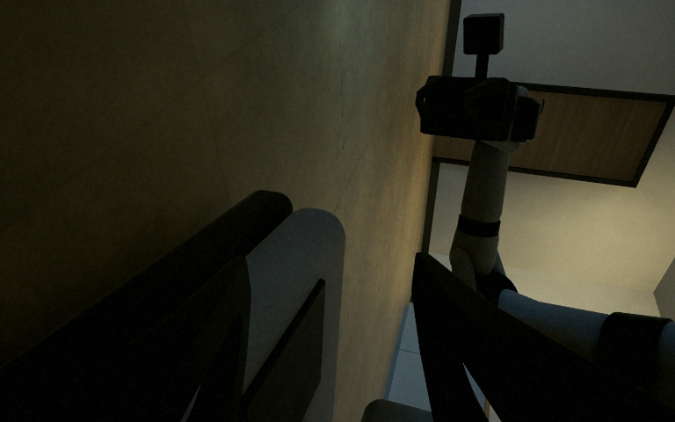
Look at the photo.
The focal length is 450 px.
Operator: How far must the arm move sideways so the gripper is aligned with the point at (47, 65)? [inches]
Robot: 8.5 in left
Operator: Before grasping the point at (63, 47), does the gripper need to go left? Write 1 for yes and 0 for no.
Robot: 1
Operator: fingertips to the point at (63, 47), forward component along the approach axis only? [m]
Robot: 0.294 m
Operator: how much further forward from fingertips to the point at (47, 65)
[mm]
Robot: 275 mm
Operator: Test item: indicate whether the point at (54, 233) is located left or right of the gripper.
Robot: left
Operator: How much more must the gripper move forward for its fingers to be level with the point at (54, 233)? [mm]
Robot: 226 mm
